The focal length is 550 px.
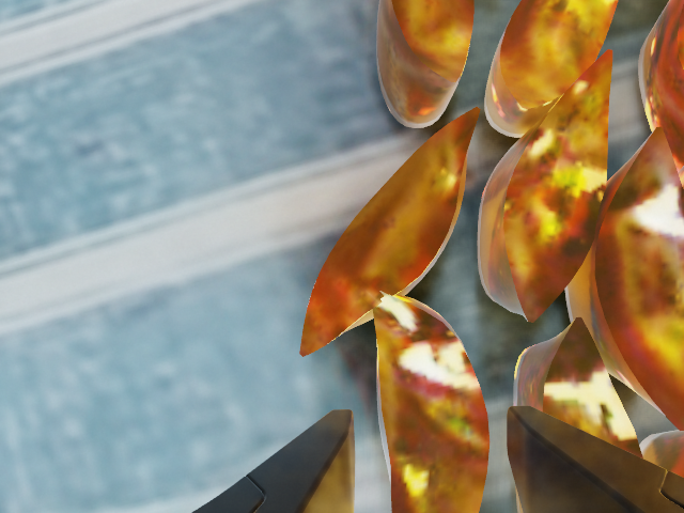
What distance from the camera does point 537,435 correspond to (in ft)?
0.284

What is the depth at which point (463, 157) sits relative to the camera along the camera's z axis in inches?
4.65

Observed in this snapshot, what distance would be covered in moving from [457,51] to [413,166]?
30mm

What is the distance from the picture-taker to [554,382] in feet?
0.376

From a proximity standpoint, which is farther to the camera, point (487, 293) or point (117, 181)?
point (117, 181)

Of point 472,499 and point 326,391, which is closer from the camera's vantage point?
point 472,499

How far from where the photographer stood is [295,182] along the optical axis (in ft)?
0.503

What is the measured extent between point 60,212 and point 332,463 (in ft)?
0.396

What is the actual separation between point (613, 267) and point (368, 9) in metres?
0.101

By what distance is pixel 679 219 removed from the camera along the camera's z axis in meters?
0.117

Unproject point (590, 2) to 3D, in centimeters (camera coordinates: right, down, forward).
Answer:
(5.9, -6.0, 12.9)

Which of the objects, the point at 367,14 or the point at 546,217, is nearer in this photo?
the point at 546,217

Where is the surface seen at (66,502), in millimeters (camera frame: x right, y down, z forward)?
(-72, 65, 143)

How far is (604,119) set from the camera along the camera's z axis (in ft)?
0.406

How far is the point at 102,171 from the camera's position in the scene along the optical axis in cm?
16.0

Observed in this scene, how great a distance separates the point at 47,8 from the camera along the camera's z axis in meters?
0.172

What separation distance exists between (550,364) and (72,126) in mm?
147
